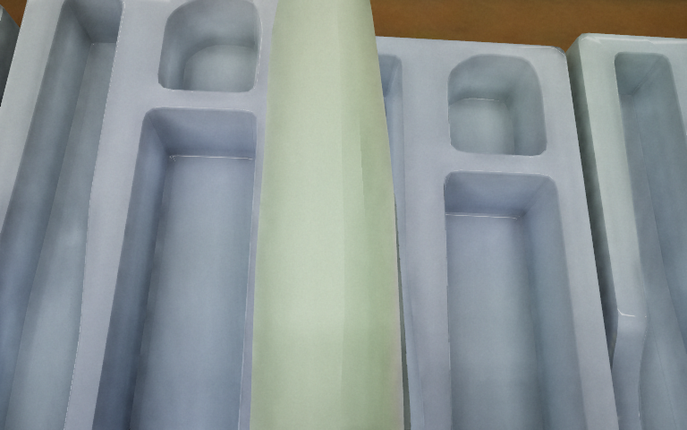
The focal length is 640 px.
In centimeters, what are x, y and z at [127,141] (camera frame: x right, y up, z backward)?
(-7.5, 2.5, -22.1)

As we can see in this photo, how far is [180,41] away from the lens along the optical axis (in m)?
0.257

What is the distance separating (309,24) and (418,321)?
11.7cm

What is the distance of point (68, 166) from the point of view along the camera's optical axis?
0.244m

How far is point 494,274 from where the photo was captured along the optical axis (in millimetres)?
244

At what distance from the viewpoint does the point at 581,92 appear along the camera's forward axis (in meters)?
0.244

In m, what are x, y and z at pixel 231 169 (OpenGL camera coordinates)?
(-0.045, 0.018, -0.254)

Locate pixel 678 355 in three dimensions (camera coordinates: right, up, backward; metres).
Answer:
(0.121, -0.051, -0.230)

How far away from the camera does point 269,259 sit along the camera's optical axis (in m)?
0.101

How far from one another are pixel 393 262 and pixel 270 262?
0.020 meters

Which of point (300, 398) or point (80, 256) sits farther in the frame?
point (80, 256)

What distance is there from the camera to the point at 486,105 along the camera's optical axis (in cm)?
26.9

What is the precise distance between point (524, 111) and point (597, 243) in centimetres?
6.2

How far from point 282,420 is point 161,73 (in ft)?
0.581

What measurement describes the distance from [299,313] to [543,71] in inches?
7.29

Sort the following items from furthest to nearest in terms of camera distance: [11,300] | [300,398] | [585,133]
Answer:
[585,133]
[11,300]
[300,398]

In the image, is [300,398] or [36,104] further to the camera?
[36,104]

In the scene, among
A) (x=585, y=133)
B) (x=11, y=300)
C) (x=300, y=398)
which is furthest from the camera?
(x=585, y=133)

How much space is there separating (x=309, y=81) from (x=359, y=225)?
0.088 feet

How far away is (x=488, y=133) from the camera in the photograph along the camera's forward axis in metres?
0.264

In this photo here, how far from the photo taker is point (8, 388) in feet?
0.688

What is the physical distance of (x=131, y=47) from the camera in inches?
9.29

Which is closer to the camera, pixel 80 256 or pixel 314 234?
pixel 314 234
